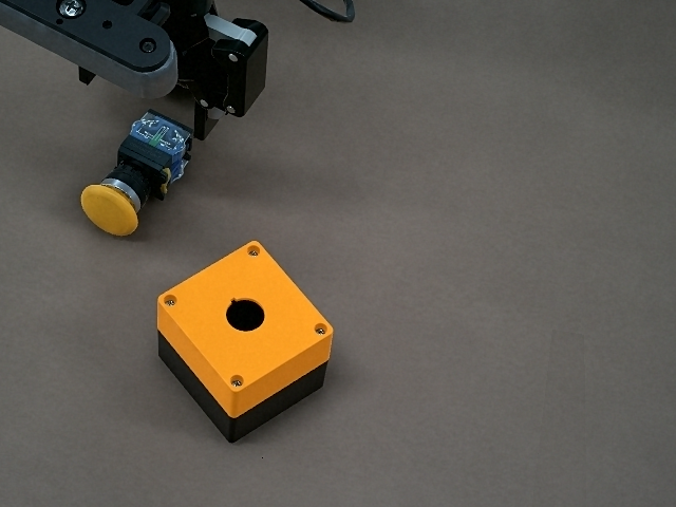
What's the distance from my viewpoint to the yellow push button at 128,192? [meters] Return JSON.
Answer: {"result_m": 1.32}
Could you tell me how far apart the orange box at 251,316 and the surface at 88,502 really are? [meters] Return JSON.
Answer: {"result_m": 0.16}
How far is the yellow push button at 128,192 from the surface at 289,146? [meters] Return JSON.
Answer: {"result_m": 0.12}
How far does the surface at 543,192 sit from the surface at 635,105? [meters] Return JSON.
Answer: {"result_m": 0.10}
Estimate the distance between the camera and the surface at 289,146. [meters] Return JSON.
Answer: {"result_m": 1.39}
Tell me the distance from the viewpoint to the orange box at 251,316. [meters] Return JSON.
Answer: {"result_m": 1.31}
